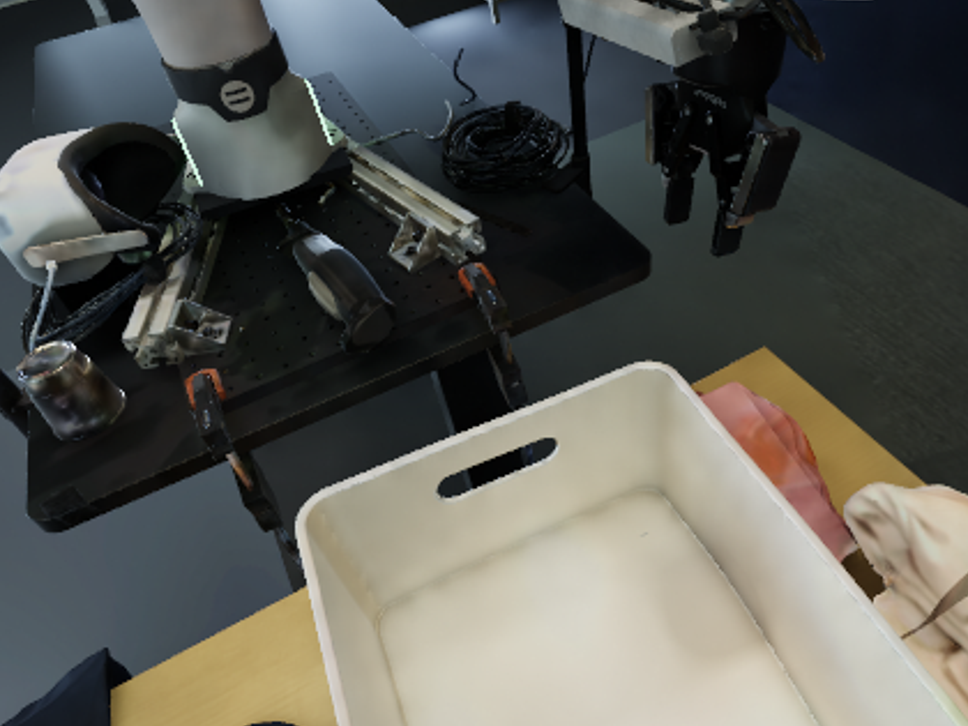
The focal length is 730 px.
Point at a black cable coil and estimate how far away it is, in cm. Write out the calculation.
Pixel: (459, 155)
Endpoints: (440, 168), (561, 127)
Size in pixels = √((561 - 440)² + (168 - 127)²) = 128 px
Actual size ≈ 15.4 cm
Depth = focal length · actual size / size in pixels = 730 · 15.4 / 128 = 87.8 cm
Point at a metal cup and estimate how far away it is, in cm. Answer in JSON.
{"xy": [72, 392], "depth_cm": 62.2}
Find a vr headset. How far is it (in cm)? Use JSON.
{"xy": [109, 187], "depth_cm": 78.7}
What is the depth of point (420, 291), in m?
0.72
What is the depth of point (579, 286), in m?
0.72
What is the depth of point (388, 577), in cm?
58.2
